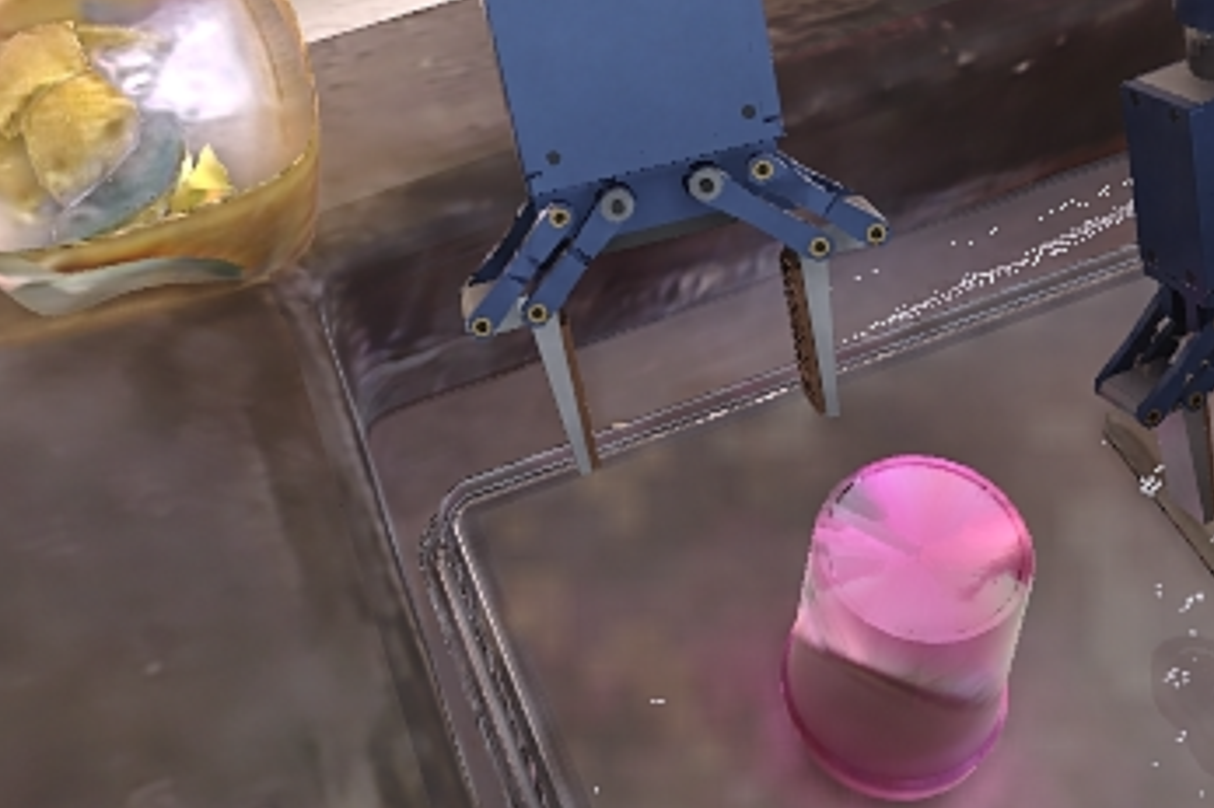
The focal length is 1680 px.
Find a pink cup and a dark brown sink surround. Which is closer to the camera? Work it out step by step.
Pink cup: at (897, 620), depth: about 59.9 cm
Dark brown sink surround: at (376, 267), depth: about 78.5 cm
Depths: 59.9 < 78.5
Closer: pink cup
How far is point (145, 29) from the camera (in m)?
0.802
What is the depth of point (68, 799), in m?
0.628
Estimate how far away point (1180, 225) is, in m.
0.619
